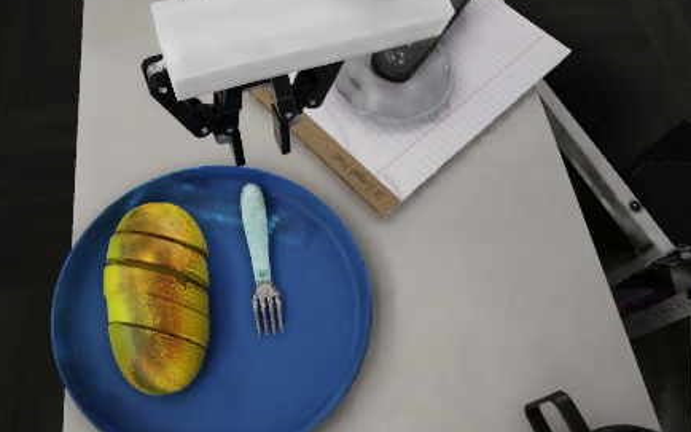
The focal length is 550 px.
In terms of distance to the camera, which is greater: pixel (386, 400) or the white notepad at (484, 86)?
white notepad at (484, 86)

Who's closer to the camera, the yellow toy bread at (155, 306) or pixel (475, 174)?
yellow toy bread at (155, 306)

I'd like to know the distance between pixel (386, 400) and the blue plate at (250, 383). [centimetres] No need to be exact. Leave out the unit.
11

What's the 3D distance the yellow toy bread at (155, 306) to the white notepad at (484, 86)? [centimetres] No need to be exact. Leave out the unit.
39

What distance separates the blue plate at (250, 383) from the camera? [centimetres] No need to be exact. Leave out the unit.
42

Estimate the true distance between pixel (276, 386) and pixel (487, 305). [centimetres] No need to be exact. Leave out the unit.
19

